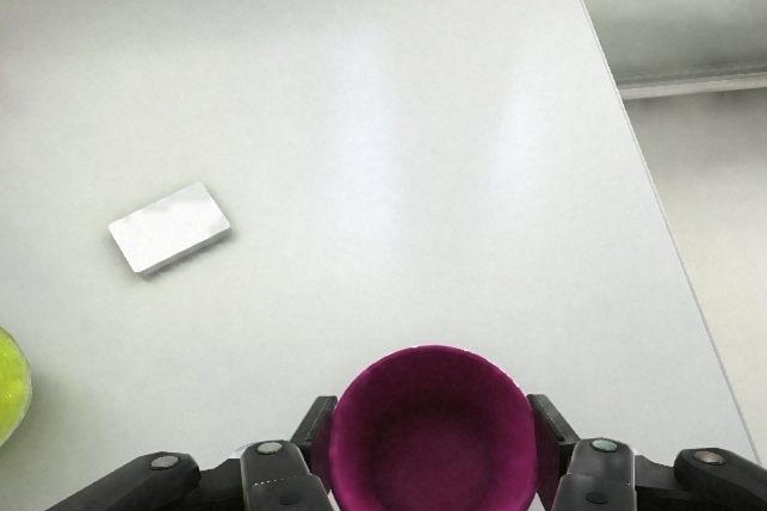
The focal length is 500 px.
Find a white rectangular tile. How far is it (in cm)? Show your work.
Location: (179, 220)
Edges: (123, 252), (216, 205)
Span in pixels = √((216 - 123)² + (252 - 205)²) = 104 px
Real span ≈ 4.9 cm
Distance = focal length × real span / span in pixels = 500 × 4.9 / 104 = 23.6 cm
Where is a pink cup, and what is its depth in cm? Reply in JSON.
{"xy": [459, 474], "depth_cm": 16.1}
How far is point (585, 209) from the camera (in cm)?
25.9
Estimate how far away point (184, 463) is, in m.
0.097
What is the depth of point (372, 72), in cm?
29.5
